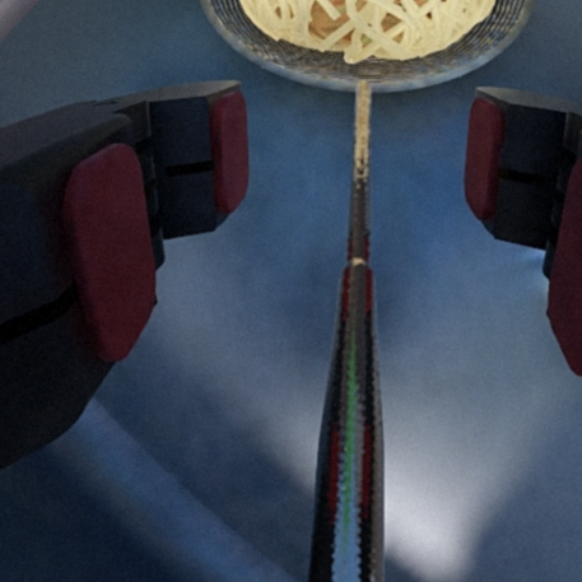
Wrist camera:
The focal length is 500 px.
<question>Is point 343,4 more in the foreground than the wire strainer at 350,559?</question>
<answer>No.</answer>
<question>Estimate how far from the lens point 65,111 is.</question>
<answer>0.101 m.</answer>
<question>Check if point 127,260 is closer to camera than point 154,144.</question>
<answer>Yes.</answer>
